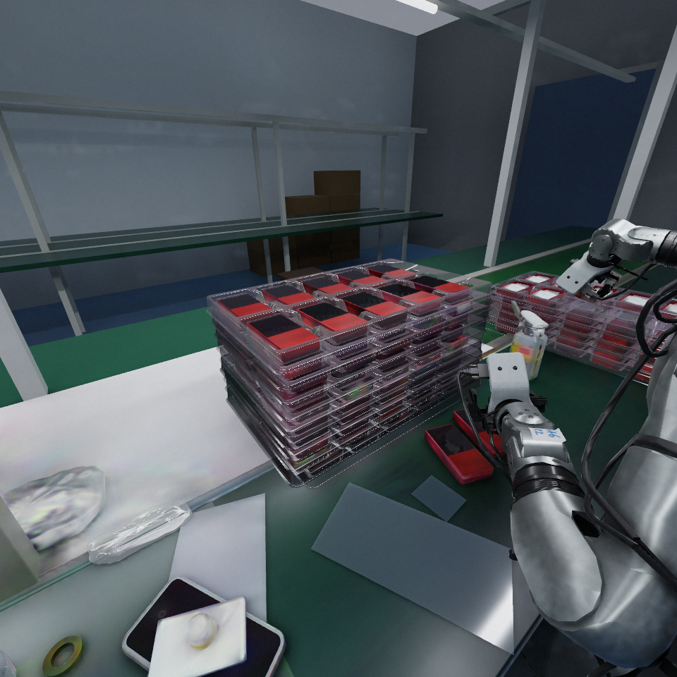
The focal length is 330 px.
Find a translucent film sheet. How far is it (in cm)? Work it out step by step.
Pixel: (418, 556)
Opposite edges: (412, 601), (452, 524)
Size in pixels = √((452 - 412)² + (601 - 524)²) = 87 px
True size ≈ 11.4 cm
Depth = focal length · true size / size in pixels = 330 · 11.4 / 87 = 43.2 cm
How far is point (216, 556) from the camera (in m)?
0.429
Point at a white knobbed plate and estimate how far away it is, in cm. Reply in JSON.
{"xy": [220, 632], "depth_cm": 34.5}
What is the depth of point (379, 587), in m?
0.395
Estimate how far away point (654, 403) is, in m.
0.259
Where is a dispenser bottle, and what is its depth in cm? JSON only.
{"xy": [531, 349], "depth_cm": 73.5}
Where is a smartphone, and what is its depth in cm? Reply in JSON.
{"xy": [177, 599], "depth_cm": 37.6}
